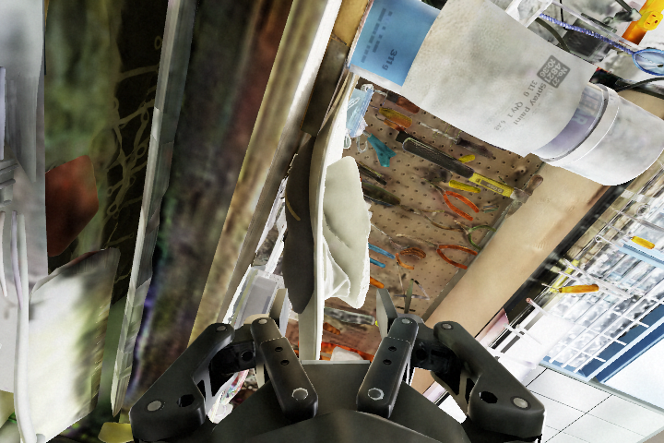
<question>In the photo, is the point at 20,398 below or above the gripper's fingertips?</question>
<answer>below</answer>
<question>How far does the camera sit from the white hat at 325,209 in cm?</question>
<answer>about 36.3 cm</answer>
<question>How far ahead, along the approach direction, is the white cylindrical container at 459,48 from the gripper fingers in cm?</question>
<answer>about 7.4 cm</answer>
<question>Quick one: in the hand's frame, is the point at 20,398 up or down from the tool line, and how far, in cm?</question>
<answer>12.1 cm down</answer>
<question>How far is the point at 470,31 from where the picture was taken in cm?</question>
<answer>about 24.4 cm</answer>
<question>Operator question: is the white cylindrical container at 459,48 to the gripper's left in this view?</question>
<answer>nope</answer>
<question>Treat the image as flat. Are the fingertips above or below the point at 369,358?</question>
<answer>above</answer>
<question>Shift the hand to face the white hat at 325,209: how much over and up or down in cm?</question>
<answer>0.5 cm left, 2.4 cm up</answer>
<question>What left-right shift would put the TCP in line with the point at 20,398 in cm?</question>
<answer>27.0 cm left</answer>
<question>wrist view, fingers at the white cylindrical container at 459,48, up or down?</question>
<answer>up</answer>
